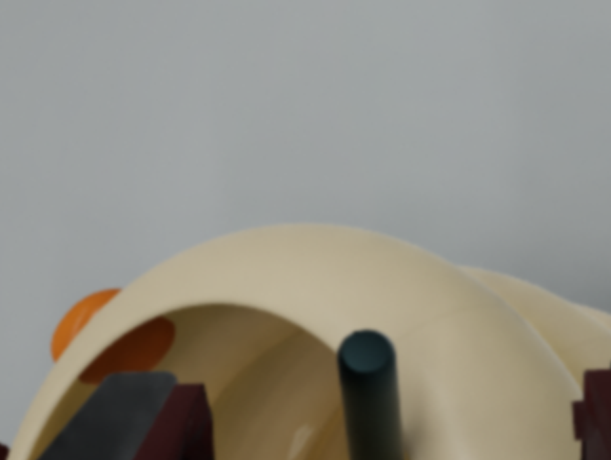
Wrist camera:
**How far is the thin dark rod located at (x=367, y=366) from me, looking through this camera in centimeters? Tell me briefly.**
The camera is 8.1 cm from the thin dark rod located at (x=367, y=366).

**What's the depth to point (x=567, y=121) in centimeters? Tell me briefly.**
Depth: 21.2 cm.

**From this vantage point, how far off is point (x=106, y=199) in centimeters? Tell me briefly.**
That's 29.8 cm.

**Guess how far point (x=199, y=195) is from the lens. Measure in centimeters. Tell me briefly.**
Somewhere near 27.5 cm.

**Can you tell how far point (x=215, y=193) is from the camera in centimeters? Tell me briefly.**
Point (x=215, y=193) sits about 27.2 cm away.

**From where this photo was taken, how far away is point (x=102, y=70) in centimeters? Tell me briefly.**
The camera is 31.2 cm from point (x=102, y=70).

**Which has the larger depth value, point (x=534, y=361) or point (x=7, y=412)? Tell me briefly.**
Looks like point (x=7, y=412).

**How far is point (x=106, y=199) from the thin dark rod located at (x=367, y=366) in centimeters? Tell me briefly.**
Roughly 22.7 cm.

